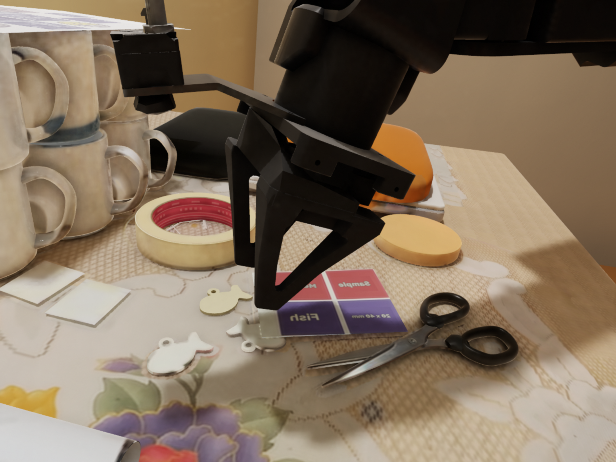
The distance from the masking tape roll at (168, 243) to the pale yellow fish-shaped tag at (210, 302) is 0.066 m.
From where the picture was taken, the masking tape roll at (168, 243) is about 0.350 m away.
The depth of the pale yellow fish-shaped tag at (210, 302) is 0.321 m.
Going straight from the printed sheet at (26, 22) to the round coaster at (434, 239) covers 0.390 m.
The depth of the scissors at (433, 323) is 0.321 m.
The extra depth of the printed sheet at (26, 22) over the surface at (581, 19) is 0.082 m.
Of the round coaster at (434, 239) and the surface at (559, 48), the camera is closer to the surface at (559, 48).
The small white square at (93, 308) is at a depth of 0.301 m.
